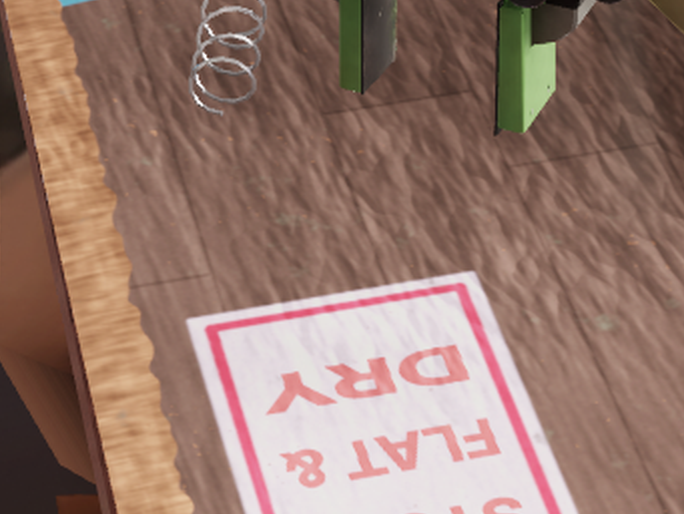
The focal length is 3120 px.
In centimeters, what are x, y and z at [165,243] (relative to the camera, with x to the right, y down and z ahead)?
(-5.0, -0.4, 87.5)

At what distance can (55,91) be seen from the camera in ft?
3.06

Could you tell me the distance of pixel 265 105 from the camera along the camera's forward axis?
3.032 feet

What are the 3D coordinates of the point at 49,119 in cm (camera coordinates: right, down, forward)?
(-8.7, -4.1, 92.1)

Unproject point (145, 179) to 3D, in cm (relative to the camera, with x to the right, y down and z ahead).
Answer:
(-5.7, -2.2, 89.8)

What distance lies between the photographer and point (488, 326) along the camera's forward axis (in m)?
0.84

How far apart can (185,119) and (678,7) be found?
0.15 m

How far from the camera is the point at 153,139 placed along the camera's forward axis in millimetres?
912

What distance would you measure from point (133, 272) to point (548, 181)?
12.3 cm

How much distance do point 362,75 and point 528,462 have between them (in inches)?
4.28

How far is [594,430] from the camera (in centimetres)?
81.1

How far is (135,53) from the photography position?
94.6cm

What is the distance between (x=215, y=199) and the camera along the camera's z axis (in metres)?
0.89

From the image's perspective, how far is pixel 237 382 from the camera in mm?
829

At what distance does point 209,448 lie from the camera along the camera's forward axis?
0.81 metres
